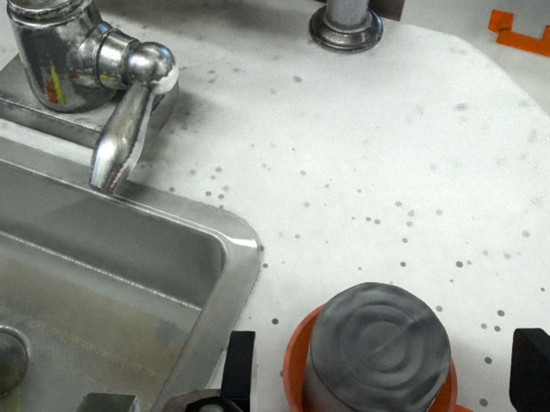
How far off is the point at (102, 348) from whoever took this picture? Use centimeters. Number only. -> 32
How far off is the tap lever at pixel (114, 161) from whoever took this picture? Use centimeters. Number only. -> 26
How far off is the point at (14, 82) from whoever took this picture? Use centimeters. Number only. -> 31
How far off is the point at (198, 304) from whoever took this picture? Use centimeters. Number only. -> 33
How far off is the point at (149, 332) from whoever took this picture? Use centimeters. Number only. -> 32
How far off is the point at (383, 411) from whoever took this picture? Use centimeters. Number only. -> 17
